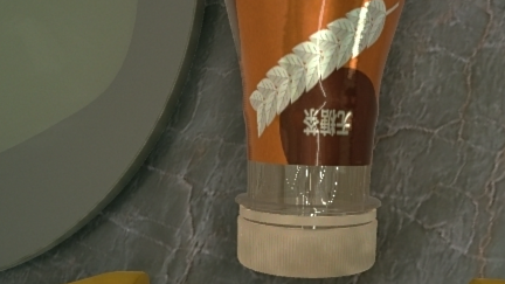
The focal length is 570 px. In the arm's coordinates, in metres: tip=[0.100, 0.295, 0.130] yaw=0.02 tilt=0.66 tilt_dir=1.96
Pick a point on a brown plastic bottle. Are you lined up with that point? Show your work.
Brown plastic bottle: pixel (317, 52)
Spot straight below the gripper: (352, 250)
Offset right in the image ≈ -0.007 m
Offset up in the image ≈ 0.047 m
Image right, in the arm's axes = (cos(yaw), sin(yaw)) = (cos(0.02), sin(0.02)) = (1.000, 0.020)
Image up, in the arm's axes = (-sin(yaw), cos(yaw)) = (-0.020, 1.000)
Move = offset right * image right + offset up * image up = -0.007 * (1.000, 0.020) + 0.047 * (-0.020, 1.000) = (-0.008, 0.047) m
Goal = tip + move = (0.100, 0.295) + (-0.008, 0.047) = (0.092, 0.342) m
Distance to move = sqrt((-0.008)^2 + 0.047^2) = 0.048 m
Lined up (within 0.02 m)? 0.048 >= 0.02, so no
